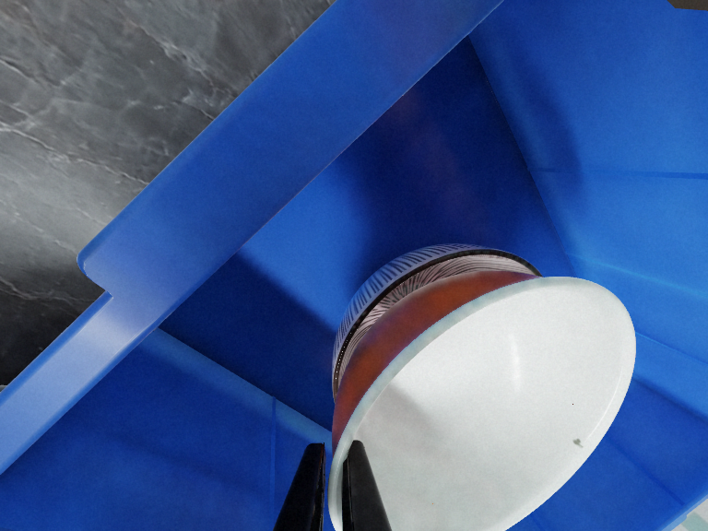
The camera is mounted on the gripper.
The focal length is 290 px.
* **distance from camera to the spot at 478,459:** 14.0 cm
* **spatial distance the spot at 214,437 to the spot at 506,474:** 13.3 cm
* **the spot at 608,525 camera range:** 22.5 cm
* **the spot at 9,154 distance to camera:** 12.1 cm
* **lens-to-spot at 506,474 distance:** 13.3 cm
